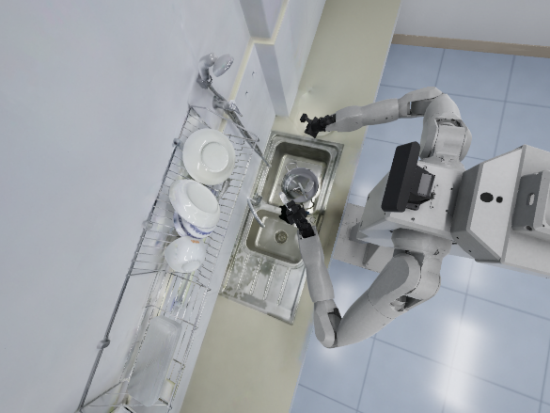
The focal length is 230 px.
[request] How far is the white deep plate at (188,201) located from the steel pot at (288,181)?
[reply] The real-world distance between the white deep plate at (188,201) and the steel pot at (288,181) is approximately 1.1 metres.
[request] Is the white bowl at (189,254) nearer the camera than the steel pot at (288,181), or is it the reverse?
[reply] Of the white bowl at (189,254) and the steel pot at (288,181), the camera is closer to the white bowl.
[request] Estimate how far from the lens the white deep plate at (188,201) is.
[reply] The white deep plate at (188,201) is at a depth of 0.7 metres.
[request] Of pixel (331,372) and the wire dish rack at (104,344), which lies nearer to the camera?
[reply] Between pixel (331,372) and the wire dish rack at (104,344), the one closer to the camera is the wire dish rack at (104,344).
[request] Say the depth of the white tray at (160,355).
[reply] Looking through the camera, the white tray at (160,355) is about 0.8 metres away.
[request] How far is pixel (353,349) located from the white tray at (160,355)?
[reply] Taking depth into account, pixel (353,349) and the white tray at (160,355) are 1.8 metres apart.
[request] Let me know the depth of pixel (342,380).
[reply] Measured from the camera, pixel (342,380) is 2.0 metres away.
